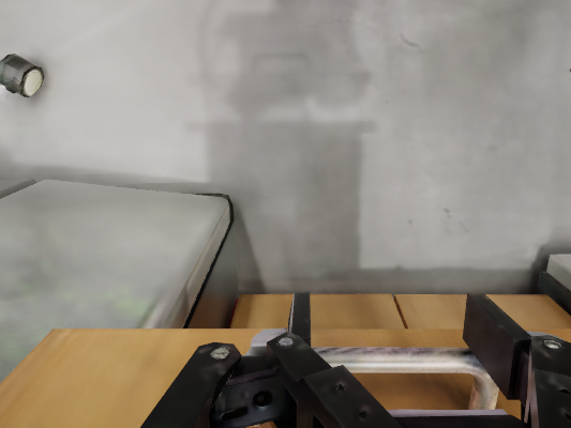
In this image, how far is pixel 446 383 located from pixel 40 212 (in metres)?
0.701

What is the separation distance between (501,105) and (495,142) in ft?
0.261

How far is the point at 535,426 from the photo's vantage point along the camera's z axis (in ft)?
0.266

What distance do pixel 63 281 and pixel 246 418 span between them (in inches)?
18.10

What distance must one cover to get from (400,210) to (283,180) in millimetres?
280

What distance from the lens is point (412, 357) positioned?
0.500ft

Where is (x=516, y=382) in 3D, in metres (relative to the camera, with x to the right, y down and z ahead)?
(0.073, 0.053, 0.123)

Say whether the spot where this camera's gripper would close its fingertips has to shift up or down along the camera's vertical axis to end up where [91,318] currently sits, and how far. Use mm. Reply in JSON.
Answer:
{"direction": "down", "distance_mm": 72}

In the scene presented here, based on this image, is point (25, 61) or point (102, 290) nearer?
point (102, 290)

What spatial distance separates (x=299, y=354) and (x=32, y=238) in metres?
0.609

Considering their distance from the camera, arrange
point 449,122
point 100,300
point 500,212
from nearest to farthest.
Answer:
point 100,300 < point 449,122 < point 500,212

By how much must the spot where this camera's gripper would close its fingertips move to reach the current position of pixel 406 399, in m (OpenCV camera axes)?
(0.012, 0.043, 0.009)

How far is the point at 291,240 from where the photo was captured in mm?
960

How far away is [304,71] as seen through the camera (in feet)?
2.729

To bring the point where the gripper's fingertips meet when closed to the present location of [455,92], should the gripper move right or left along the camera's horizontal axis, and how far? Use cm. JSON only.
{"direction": "right", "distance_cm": 31.8}

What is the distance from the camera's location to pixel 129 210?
0.732m

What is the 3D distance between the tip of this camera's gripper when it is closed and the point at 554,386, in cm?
8.1

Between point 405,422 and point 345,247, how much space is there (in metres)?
0.881

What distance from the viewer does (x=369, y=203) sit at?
921 mm

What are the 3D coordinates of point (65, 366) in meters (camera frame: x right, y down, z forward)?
(-0.109, 0.076, 0.202)

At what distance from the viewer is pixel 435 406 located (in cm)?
17.2

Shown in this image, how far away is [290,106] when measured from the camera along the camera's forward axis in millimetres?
857

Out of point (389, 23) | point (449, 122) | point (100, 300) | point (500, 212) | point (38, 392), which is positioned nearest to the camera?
point (38, 392)

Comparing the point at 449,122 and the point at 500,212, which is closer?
the point at 449,122

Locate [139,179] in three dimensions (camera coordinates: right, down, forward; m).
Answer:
(-0.332, -0.080, 0.926)

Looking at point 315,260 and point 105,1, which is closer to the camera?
point 105,1

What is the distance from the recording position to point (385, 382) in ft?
0.610
